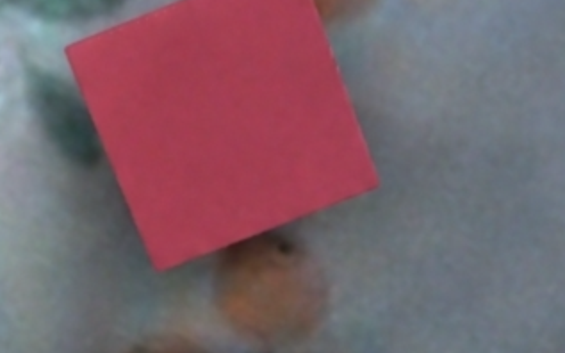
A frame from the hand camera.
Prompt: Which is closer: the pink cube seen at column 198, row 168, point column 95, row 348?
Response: pink cube seen at column 198, row 168

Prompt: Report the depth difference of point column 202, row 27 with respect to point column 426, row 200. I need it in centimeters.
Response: -4.2

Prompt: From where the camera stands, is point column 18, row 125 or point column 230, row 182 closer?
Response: point column 230, row 182

